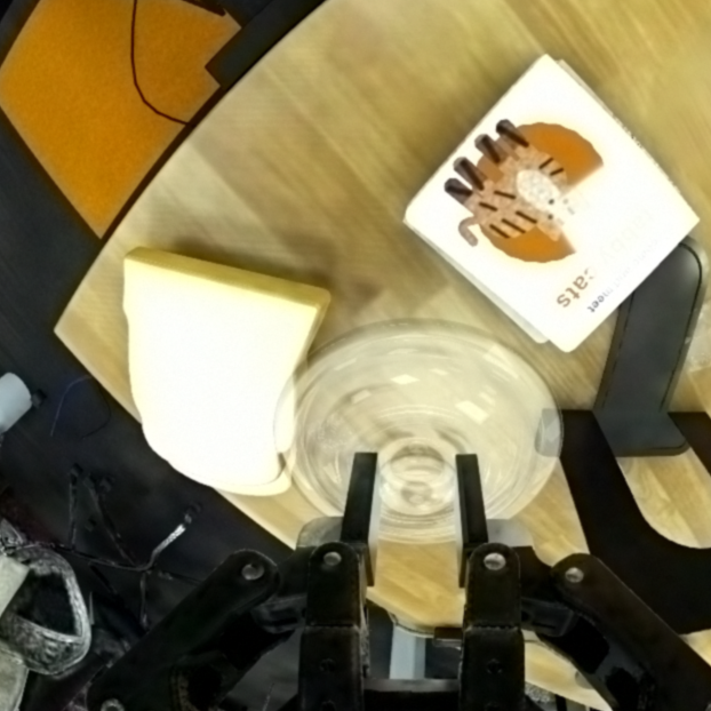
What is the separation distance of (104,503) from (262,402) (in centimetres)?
151.7

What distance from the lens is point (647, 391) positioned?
0.24m

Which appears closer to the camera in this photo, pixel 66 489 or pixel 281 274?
pixel 281 274

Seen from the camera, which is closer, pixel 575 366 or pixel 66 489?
pixel 575 366

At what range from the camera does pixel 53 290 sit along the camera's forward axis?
1150 mm

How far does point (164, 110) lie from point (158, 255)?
87.4 cm

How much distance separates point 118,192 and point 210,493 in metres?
0.93

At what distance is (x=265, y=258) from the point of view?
0.24 meters

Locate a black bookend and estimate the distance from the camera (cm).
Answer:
[625, 543], 16.1 cm

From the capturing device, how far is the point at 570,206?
166 millimetres

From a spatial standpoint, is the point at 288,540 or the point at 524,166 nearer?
the point at 524,166

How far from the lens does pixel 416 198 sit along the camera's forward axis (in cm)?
17.6

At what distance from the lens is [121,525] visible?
1625mm

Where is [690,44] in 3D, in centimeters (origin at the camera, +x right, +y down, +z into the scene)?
(15.8, -15.2, 14.8)

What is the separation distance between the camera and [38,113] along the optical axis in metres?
0.91

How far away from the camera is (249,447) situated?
25.3 centimetres

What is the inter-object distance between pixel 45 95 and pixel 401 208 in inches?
47.54

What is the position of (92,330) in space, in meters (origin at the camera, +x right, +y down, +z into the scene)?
(-0.179, -0.014, 0.284)
